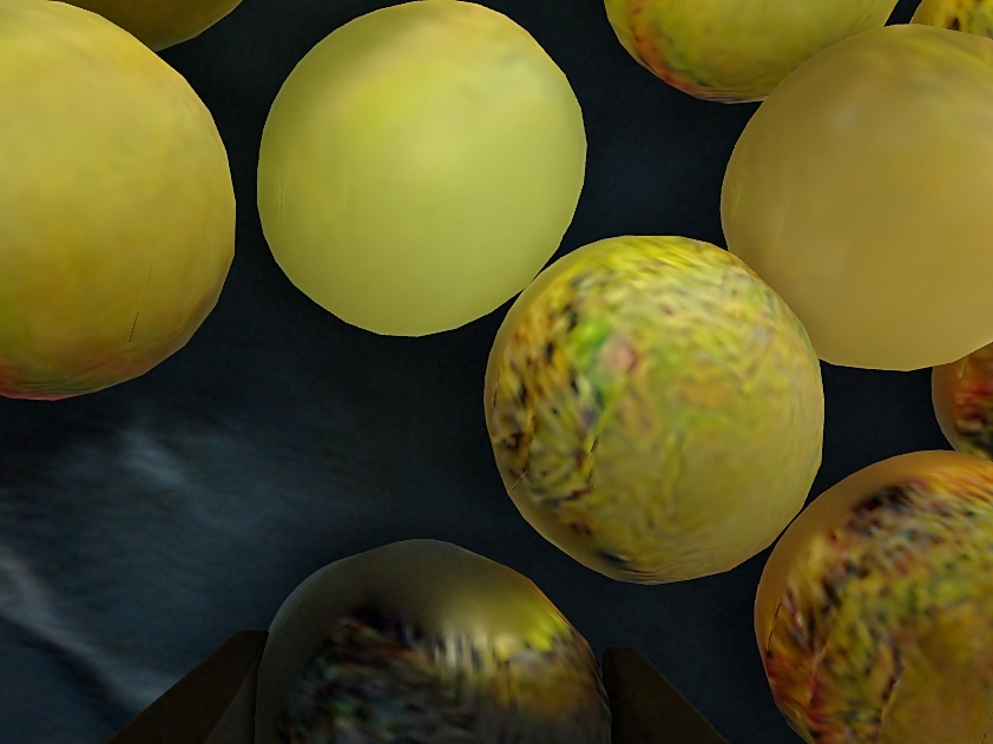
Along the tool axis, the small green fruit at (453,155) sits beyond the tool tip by 1.0 cm.
